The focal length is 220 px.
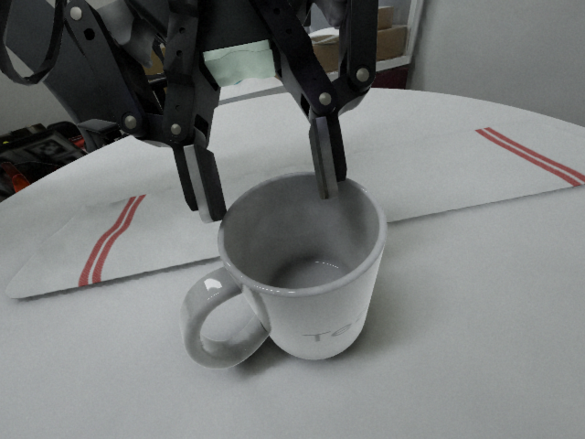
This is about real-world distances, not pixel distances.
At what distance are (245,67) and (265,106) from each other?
1.593ft

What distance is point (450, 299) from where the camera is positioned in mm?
161

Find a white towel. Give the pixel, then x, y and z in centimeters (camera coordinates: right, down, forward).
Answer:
[538,152], at (30.8, -8.4, 26.3)

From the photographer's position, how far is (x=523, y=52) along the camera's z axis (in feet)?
1.650

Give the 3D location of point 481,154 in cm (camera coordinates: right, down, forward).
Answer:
(24.8, -8.6, 27.8)

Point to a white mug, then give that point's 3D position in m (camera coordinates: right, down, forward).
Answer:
(283, 275), at (-0.007, 0.048, 0.187)

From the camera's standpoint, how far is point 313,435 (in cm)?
12.1

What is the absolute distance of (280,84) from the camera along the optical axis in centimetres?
68.8

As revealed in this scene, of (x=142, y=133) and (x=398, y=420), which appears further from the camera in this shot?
(x=398, y=420)

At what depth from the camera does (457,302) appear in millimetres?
159

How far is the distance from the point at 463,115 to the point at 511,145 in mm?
119

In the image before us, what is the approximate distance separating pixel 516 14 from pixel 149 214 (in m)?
0.875

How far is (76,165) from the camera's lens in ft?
1.426

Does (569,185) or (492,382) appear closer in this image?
(492,382)

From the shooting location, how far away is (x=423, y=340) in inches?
5.71

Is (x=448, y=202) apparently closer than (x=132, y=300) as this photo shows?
No

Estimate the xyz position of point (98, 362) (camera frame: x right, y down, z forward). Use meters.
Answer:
(-0.145, 0.107, 0.166)

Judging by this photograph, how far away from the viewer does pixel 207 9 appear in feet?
0.306

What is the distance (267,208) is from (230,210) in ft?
0.101
